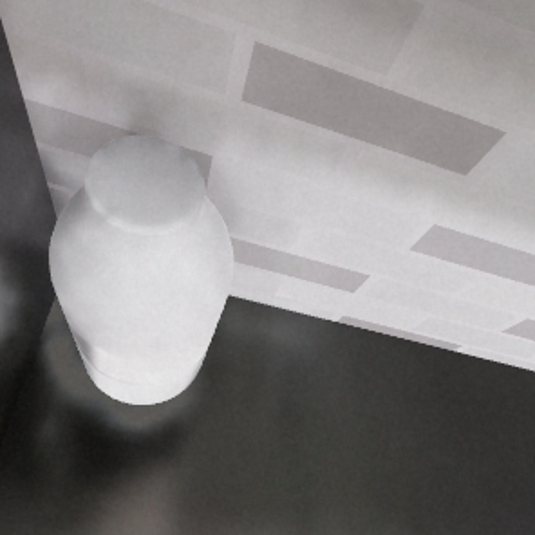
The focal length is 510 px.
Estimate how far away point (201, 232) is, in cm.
7.8
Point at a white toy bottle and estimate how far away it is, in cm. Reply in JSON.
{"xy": [140, 201], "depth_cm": 6.9}
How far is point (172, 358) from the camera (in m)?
0.10
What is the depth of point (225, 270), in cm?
8.8
